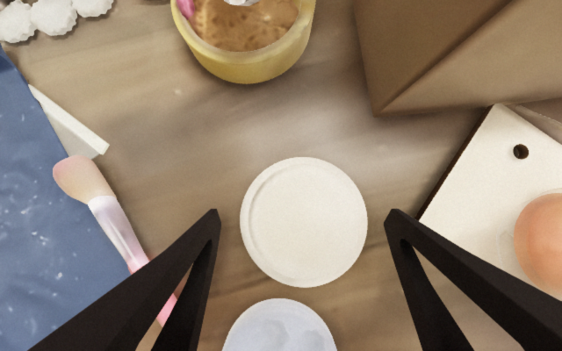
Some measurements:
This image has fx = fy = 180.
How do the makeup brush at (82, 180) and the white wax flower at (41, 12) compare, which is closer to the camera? The makeup brush.
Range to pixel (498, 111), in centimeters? Around 12.0 cm.
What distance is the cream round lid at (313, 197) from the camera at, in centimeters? Around 11.5 cm.
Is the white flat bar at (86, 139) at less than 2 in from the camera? No.
